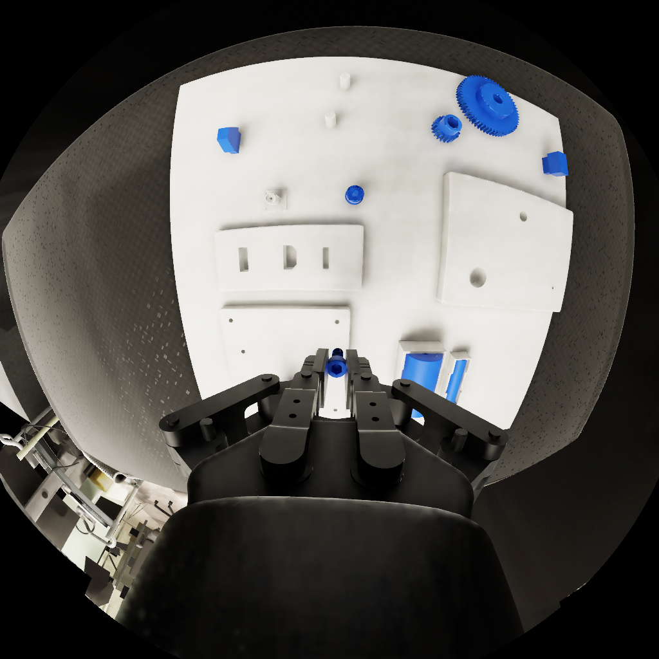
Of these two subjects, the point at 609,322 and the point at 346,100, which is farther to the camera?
the point at 609,322

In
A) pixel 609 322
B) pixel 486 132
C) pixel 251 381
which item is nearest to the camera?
pixel 251 381

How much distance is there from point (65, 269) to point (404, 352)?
437mm

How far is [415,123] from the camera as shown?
0.141m

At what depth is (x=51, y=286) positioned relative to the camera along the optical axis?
205mm

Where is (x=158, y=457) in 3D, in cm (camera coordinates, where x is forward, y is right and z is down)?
(31.5, -29.1, 21.8)

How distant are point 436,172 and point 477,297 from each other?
0.350 feet

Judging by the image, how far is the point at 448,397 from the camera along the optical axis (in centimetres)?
21.8

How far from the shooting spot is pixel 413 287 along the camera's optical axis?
0.633 feet

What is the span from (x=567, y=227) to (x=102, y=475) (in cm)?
189.7

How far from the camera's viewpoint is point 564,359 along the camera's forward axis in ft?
0.723

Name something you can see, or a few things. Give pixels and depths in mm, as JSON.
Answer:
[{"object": "small blue block", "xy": [227, 136], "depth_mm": 128}]

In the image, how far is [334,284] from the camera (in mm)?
187

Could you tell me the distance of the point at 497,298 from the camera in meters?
0.179

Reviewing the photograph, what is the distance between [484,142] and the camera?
0.140 metres

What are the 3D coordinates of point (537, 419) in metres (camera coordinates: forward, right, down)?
(0.258, 0.304, 0.133)

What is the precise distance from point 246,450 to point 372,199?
0.178 m

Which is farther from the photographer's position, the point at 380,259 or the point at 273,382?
the point at 380,259
